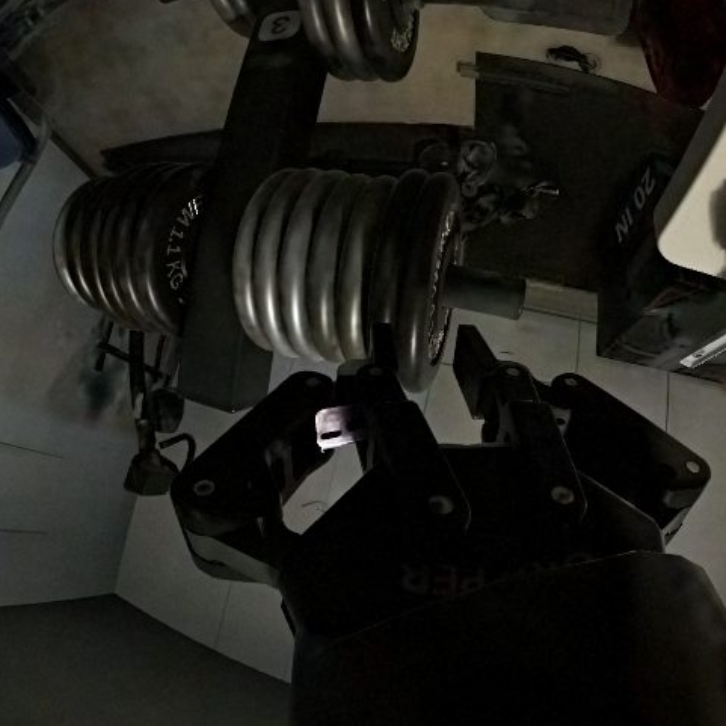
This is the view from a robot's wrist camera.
Given the point at 145,91 and the gym weight at 412,343, return the one farther from the camera.
A: the gym weight at 412,343
B: the point at 145,91
B
Distance of the point at 702,370 from camera < 200 centimetres?
A: Yes
B: No
A
From where this photo was taken, how far away is the point at 504,142?
A: 57.9 centimetres
B: 124.0 centimetres
B
Camera distance of the barbell plate at 267,270?
A: 42.9 centimetres
B: 30.0 centimetres
C: 61.3 centimetres
D: 21.0 centimetres
D
